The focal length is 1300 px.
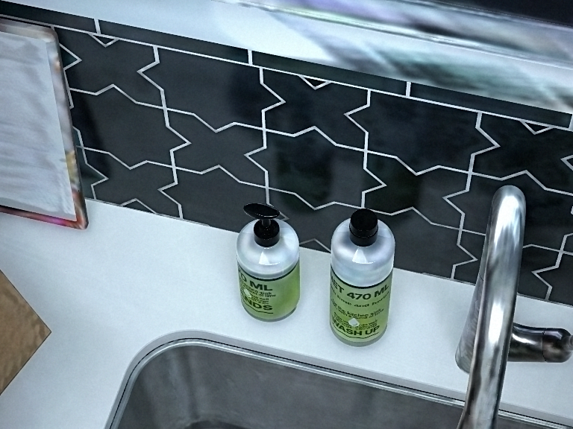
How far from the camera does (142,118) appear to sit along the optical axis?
4.505ft

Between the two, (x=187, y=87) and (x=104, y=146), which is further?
(x=104, y=146)

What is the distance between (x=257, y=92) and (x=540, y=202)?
305 mm

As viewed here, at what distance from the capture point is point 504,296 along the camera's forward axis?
1.032 meters

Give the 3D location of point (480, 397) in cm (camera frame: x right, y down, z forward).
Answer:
(15.5, 14.7, 104.2)

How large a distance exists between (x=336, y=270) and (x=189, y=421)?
0.370m

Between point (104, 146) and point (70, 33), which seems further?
point (104, 146)

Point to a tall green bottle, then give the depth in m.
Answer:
(359, 290), 1.323 m

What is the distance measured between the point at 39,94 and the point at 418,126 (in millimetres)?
399

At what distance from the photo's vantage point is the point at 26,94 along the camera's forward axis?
1361 millimetres

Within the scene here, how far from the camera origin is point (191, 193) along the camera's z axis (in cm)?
147.1

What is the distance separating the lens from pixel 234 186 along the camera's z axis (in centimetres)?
143.5

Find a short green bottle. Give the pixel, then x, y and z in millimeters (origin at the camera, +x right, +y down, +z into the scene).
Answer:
(260, 297), at (-28, 90, 1400)

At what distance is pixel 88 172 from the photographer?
58.81 inches

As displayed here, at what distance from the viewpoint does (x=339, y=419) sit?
1508 millimetres

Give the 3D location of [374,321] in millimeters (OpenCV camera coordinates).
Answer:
(94, 114, 1384)

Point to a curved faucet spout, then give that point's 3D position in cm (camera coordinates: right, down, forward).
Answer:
[503, 226], at (17.8, 1.0, 106.3)

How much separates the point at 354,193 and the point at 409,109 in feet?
0.554

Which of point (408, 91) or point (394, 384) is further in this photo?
point (394, 384)

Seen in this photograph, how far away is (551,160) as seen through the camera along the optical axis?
1.246 meters
